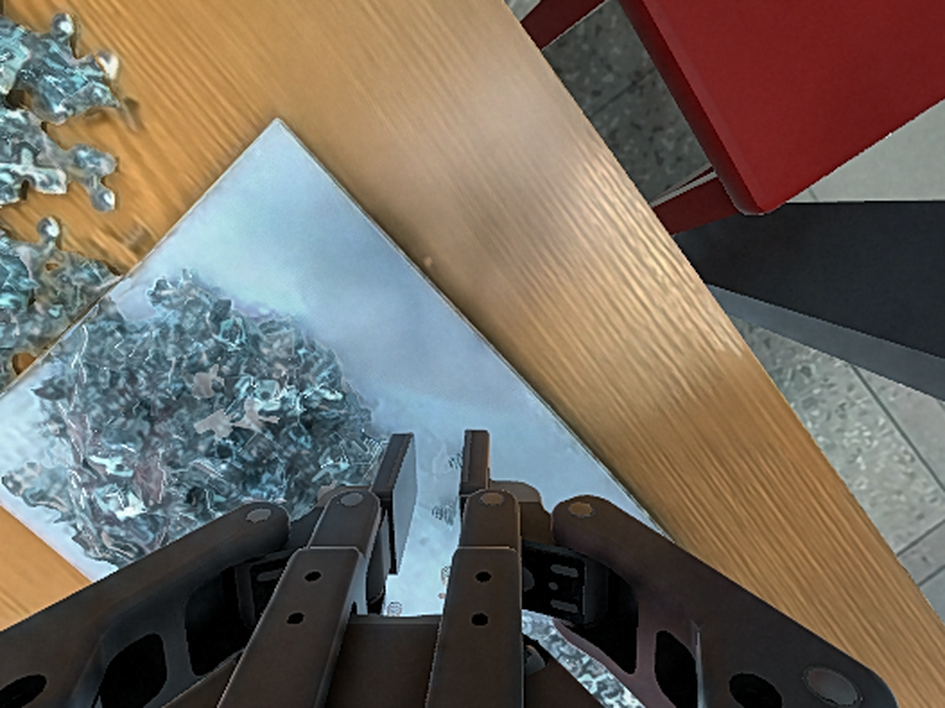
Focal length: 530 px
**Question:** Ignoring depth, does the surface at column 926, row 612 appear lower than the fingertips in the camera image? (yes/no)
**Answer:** yes

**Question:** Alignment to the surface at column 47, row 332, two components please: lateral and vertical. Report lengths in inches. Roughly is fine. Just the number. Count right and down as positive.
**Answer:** (-6, -1)

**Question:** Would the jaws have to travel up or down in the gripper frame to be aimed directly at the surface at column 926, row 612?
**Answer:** down

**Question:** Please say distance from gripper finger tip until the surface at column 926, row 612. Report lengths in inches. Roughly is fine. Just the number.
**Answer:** 9

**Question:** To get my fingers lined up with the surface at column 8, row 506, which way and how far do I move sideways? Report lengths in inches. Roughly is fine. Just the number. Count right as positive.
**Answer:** -7

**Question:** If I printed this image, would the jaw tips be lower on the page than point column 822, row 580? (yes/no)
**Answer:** no

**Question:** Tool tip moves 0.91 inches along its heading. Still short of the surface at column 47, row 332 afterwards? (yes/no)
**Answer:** yes

